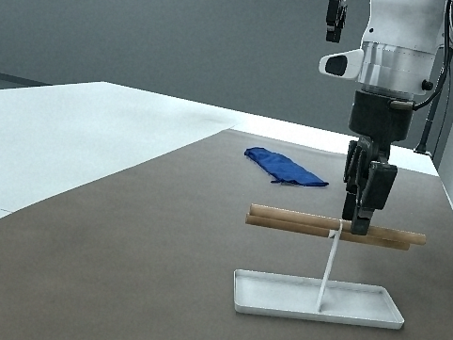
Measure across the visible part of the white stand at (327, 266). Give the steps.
Actual size ≈ 14.1 cm
Opposite edges: (318, 321), (336, 219)
Size in pixels = sqrt((336 - 318)^2 + (321 - 219)^2) = 104 px
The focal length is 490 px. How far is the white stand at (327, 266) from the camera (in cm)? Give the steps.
Distance = focal length * actual size / size in pixels = 490 * 14.1 / 104 = 66.4 cm
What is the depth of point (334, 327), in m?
0.666
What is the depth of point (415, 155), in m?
2.085
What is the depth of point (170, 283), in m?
0.696
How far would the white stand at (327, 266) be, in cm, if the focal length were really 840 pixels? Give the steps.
Distance = focal length * actual size / size in pixels = 840 * 14.1 / 104 = 113.9 cm
